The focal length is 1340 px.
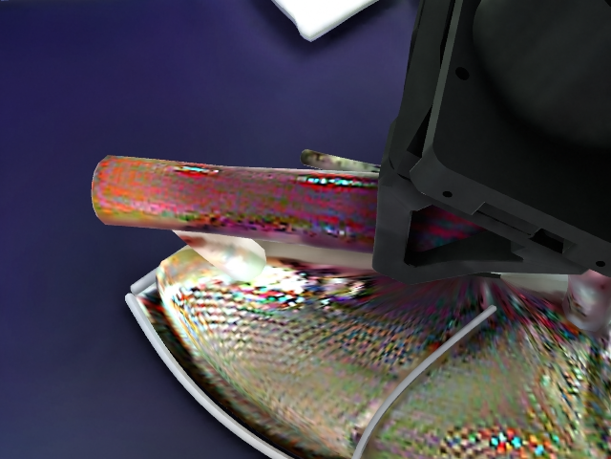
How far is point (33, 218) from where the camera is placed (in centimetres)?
56.4

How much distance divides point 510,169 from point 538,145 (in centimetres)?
1.3

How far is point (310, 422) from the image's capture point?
482mm

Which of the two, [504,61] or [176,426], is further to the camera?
[176,426]

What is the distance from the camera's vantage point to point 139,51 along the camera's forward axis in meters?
0.607

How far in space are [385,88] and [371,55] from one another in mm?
19

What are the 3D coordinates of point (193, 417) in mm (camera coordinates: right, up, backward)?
(-43, -71, -511)

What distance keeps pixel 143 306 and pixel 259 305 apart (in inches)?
2.78

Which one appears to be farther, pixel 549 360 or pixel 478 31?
pixel 549 360

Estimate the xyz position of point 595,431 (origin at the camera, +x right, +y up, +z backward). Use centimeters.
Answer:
(9.7, -6.7, -44.8)

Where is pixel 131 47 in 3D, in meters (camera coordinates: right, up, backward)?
(-0.079, 0.082, -0.609)

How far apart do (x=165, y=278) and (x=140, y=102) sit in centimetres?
11.2

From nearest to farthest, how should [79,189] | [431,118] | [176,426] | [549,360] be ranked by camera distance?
[431,118] < [549,360] < [176,426] < [79,189]

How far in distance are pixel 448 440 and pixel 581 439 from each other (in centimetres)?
4.5

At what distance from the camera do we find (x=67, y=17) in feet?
2.038

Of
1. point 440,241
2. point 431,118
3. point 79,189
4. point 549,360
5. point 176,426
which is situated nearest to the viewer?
point 431,118

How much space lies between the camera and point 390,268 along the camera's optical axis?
42.6 centimetres

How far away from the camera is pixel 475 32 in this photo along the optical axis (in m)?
0.352

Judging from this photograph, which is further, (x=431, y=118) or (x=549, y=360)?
(x=549, y=360)

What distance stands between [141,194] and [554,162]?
0.154m

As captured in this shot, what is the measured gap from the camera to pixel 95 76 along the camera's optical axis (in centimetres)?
60.1

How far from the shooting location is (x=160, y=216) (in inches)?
17.42

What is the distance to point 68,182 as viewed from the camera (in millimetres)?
573
